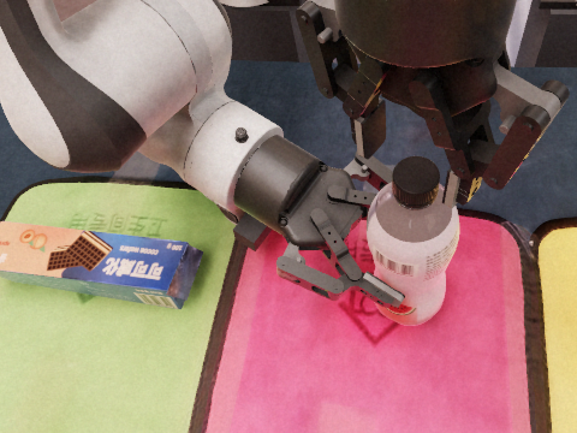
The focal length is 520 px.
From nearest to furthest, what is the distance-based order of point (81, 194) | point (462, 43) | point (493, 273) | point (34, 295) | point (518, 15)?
point (462, 43), point (493, 273), point (34, 295), point (81, 194), point (518, 15)

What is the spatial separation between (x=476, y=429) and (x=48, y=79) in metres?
0.420

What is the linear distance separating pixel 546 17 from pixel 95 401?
2.387 feet

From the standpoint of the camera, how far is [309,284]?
0.430 m

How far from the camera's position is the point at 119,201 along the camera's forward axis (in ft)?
2.070

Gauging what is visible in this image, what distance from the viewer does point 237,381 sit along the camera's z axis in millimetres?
499

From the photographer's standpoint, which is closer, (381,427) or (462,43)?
(462,43)

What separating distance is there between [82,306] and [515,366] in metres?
0.436

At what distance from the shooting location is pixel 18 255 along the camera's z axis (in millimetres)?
555

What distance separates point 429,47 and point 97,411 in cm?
46.3

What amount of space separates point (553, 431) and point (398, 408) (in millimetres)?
131

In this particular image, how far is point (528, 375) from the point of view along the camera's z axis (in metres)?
0.453

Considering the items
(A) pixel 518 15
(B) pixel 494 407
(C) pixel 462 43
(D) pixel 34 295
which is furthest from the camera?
(A) pixel 518 15

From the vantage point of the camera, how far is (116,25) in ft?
1.189

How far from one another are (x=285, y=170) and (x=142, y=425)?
27.2 cm

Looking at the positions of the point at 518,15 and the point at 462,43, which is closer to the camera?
the point at 462,43

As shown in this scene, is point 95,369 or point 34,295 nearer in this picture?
point 95,369

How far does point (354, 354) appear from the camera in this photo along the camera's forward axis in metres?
0.492

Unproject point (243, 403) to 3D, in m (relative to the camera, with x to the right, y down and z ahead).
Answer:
(-0.041, 0.172, 0.487)

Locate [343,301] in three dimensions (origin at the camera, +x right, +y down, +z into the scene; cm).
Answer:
(5.5, 8.4, 52.0)

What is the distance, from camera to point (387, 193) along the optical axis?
360 mm

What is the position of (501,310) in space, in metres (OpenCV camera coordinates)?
(0.204, 0.090, 0.487)

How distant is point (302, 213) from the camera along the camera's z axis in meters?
0.450
